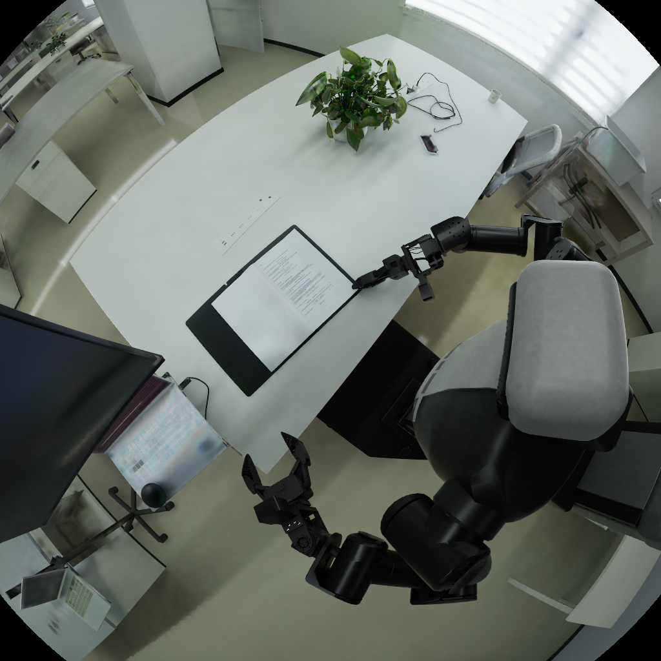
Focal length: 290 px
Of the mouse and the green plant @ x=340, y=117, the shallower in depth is the mouse.
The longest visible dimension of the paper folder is forty-nine centimetres.
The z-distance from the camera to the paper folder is eighty-eight centimetres.
